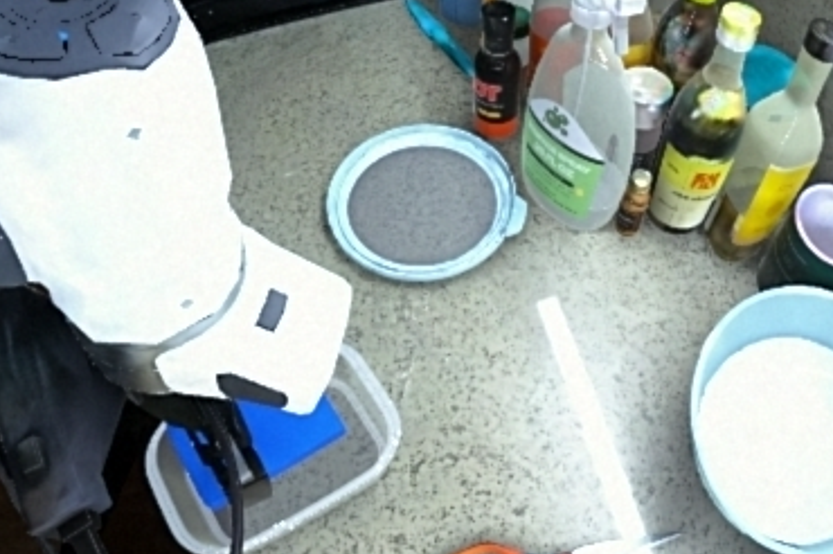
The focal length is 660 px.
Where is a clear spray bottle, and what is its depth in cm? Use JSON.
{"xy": [584, 120], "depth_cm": 51.9}
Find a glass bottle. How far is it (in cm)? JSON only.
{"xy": [771, 165], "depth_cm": 46.4}
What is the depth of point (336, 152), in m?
0.720
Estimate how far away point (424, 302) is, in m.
0.601
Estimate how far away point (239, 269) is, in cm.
27.3
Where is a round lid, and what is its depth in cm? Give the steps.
Location: (442, 188)
Opposite edges: (340, 244), (504, 162)
Size in the image = √((504 - 340)² + (244 - 162)²) = 183 px
Actual size ≈ 19.0 cm
Distance = focal length · actual size / size in the image = 660 · 19.0 / 183 = 68.5 cm
